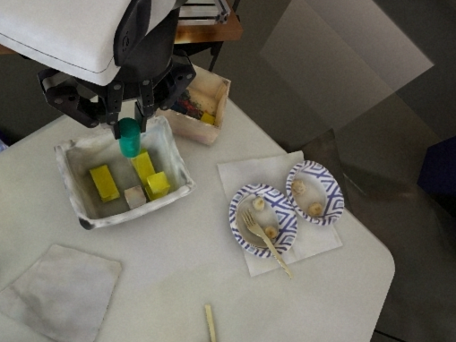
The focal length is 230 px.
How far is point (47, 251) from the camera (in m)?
0.369
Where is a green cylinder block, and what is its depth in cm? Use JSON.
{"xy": [128, 131], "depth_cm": 28.5}
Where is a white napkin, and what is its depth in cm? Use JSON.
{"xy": [69, 310], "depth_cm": 35.1}
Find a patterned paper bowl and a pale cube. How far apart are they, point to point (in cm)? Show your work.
Patterned paper bowl: pixel (314, 173), depth: about 55.0 cm
Pale cube: pixel (133, 193), depth: about 39.8 cm
Difference in the image plane: about 38.7 cm
Depth difference = 55.0 - 39.8 = 15.2 cm
Total distance = sqrt(difference in the image plane^2 + depth difference^2) = sqrt(38.7^2 + 15.2^2) = 41.6 cm
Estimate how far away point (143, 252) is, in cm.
41.0
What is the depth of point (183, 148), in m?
0.495
